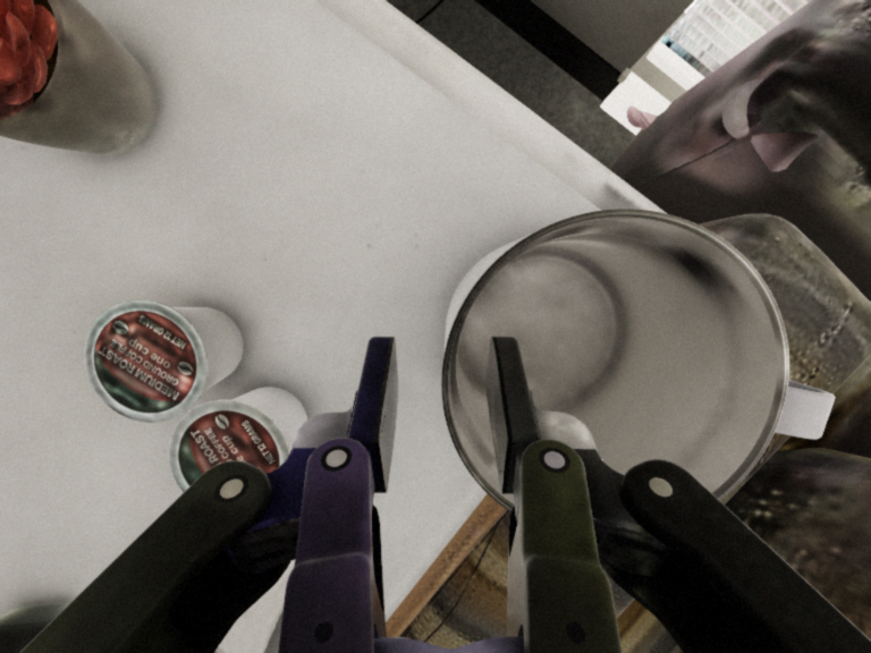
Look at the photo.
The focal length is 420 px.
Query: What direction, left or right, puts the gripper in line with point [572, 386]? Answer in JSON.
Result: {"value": "right"}
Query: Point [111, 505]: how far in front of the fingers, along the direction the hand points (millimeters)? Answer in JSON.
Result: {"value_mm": 30}
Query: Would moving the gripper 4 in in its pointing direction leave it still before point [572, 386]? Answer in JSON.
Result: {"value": false}
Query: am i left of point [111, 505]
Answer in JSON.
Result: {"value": false}
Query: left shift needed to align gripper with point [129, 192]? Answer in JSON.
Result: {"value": true}
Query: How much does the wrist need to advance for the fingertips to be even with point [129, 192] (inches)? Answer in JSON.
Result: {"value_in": 4.2}
